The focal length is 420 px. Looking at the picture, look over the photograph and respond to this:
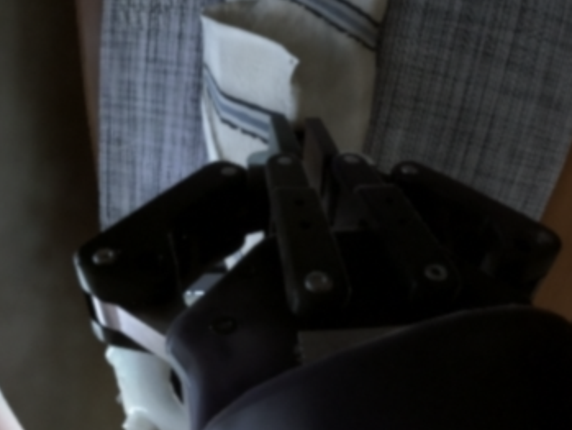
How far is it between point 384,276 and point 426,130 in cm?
18.9

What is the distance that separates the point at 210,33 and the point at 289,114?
0.078 meters

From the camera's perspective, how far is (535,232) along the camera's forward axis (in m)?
0.105

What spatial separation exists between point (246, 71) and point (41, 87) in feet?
0.810

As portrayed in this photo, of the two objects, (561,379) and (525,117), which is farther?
(525,117)

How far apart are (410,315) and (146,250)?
5.7 centimetres

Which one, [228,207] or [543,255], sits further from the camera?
[228,207]

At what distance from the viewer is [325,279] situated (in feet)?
0.262

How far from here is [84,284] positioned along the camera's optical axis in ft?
0.278

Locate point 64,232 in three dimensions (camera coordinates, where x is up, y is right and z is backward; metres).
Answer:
(-0.022, -0.226, -0.391)

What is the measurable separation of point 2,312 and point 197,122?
0.241m

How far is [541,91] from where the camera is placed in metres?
0.231

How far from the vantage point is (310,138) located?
6.14 inches

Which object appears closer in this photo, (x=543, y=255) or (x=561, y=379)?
(x=561, y=379)

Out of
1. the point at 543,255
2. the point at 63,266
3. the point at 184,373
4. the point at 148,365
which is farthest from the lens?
the point at 63,266

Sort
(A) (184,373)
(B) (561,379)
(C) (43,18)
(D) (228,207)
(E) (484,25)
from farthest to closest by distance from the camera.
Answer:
1. (C) (43,18)
2. (E) (484,25)
3. (D) (228,207)
4. (A) (184,373)
5. (B) (561,379)

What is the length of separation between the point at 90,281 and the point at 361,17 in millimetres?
206

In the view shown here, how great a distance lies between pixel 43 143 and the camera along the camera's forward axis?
336 mm

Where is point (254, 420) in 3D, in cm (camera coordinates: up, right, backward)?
(-2.5, -0.3, -4.7)

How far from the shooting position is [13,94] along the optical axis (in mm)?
284

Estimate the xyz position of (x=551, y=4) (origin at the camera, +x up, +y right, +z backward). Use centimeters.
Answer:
(12.2, 17.2, -20.4)

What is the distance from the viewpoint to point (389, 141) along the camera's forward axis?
26.2cm

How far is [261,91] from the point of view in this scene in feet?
0.597
